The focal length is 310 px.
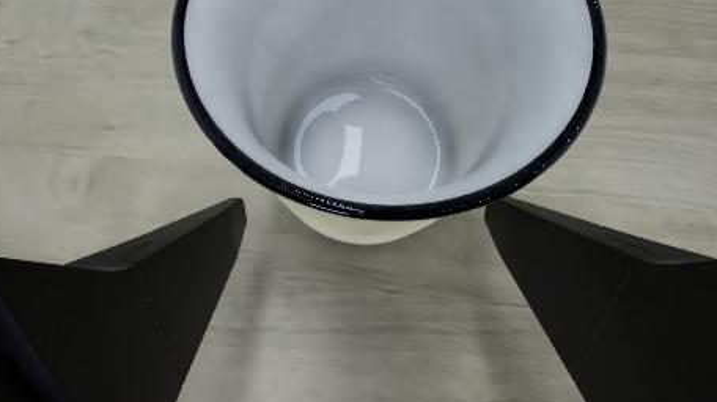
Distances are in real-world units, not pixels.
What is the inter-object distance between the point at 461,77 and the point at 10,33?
24.6cm

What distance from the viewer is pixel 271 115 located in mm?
122

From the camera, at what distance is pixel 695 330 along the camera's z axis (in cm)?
5.4

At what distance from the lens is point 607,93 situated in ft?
0.550

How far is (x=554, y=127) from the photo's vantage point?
0.064 metres

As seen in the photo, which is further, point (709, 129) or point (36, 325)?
point (709, 129)

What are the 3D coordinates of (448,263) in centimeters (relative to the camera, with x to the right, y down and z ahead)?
(4.0, 2.8, 14.0)

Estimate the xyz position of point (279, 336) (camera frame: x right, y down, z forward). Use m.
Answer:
(-0.034, 0.057, 0.128)

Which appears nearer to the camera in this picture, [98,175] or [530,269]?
[530,269]

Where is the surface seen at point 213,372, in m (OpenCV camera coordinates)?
(-0.060, 0.070, 0.123)

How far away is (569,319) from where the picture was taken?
0.079 metres

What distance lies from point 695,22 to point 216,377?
308 mm

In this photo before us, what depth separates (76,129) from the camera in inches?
5.80

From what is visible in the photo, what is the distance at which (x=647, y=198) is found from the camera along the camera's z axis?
153 mm

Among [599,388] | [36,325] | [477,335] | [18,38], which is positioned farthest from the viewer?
[18,38]

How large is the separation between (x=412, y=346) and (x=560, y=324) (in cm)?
6.3

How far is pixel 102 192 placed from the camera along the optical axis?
14.0 centimetres

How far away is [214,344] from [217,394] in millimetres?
19

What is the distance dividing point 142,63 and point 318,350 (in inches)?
6.87

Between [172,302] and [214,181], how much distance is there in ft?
0.285

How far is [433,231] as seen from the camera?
143 millimetres

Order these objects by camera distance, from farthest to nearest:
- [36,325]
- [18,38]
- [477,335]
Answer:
[18,38] > [477,335] > [36,325]
